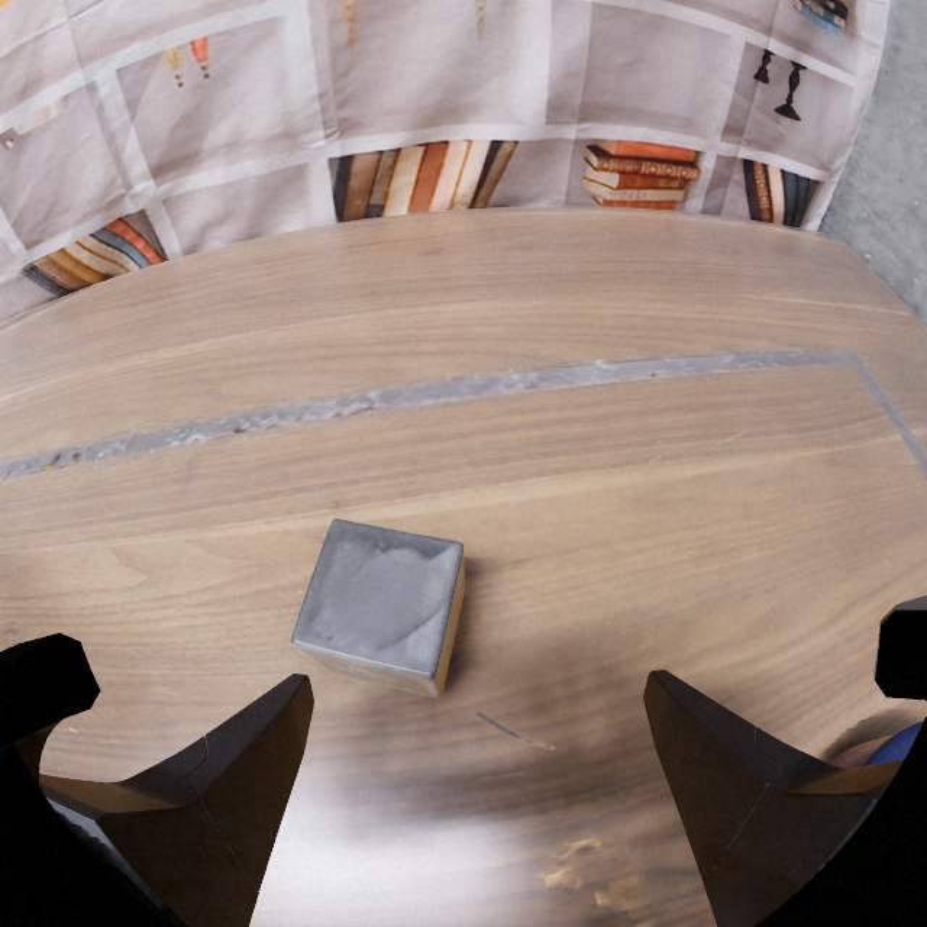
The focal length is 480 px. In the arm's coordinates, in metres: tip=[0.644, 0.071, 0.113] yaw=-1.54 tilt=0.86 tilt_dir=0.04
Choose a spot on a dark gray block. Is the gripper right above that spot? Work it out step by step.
Dark gray block: pixel (410, 613)
Spot straight below the gripper: (474, 722)
Gap right in the picture ≈ -0.023 m
Gap up in the picture ≈ 0.034 m
Picture right, in the arm's axes = (cos(yaw), sin(yaw)) = (cos(-1.54), sin(-1.54)) = (0.031, -1.000)
Picture up, in the arm's axes = (-sin(yaw), cos(yaw)) = (1.000, 0.031)
Move = gap right · picture right + gap up · picture up = -0.023 · (0.031, -1.000) + 0.034 · (1.000, 0.031) = (0.033, 0.024) m
New position = tip + move = (0.644, 0.071) + (0.033, 0.024) = (0.677, 0.095) m
Distance to move = √(0.033² + 0.024²) = 0.041 m
Lined up (within 0.02 m)? 0.041 ≥ 0.02, so no
